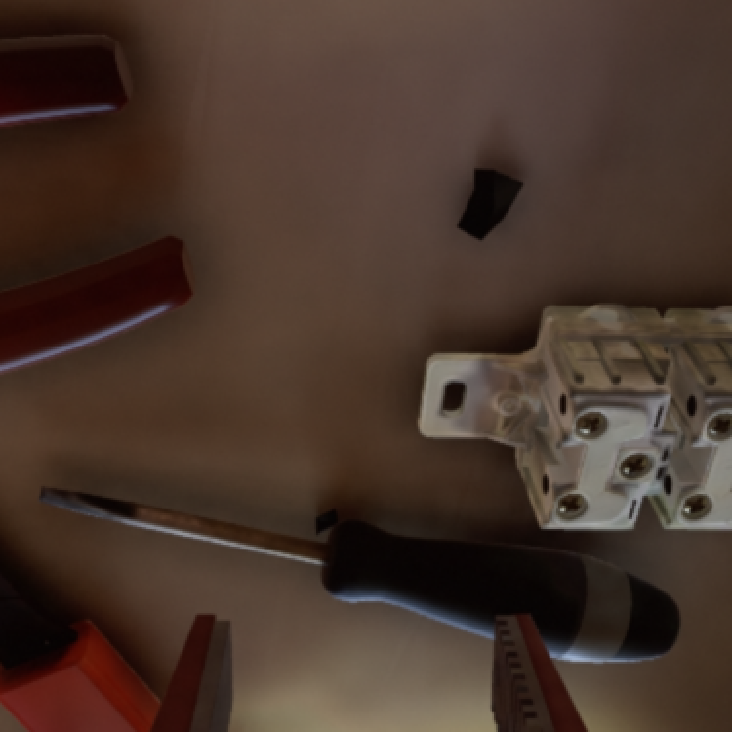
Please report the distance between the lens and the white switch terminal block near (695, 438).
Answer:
211 mm
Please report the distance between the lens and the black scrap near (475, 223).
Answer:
210 mm
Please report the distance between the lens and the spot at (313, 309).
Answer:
220 mm
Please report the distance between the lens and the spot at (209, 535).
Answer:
238 mm
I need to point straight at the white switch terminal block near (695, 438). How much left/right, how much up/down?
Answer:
63 mm to the right; 44 mm up
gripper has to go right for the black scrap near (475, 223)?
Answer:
yes
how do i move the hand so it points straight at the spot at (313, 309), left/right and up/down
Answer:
10 mm to the left; 65 mm up
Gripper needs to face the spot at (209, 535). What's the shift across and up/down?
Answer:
32 mm to the left; 15 mm up
